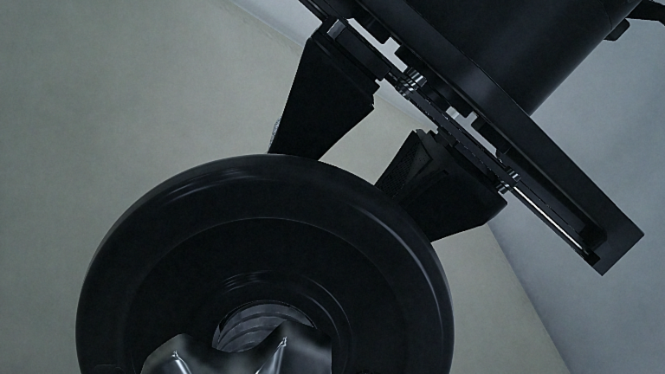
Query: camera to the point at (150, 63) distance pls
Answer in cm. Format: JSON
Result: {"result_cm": 50}
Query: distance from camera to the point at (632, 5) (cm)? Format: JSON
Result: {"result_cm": 18}
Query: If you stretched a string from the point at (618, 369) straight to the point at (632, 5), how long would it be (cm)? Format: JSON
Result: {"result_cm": 51}
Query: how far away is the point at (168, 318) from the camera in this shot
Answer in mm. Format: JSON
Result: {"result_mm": 156}
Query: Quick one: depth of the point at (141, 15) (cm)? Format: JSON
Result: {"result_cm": 55}
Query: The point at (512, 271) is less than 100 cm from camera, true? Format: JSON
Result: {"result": true}
